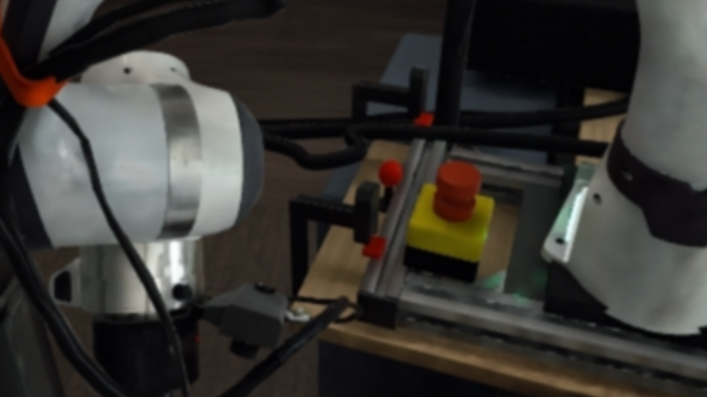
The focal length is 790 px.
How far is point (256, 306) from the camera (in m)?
0.527
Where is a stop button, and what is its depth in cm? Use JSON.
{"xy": [433, 249], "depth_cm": 70.9}
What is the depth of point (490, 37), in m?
1.048
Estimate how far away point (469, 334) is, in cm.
70.2
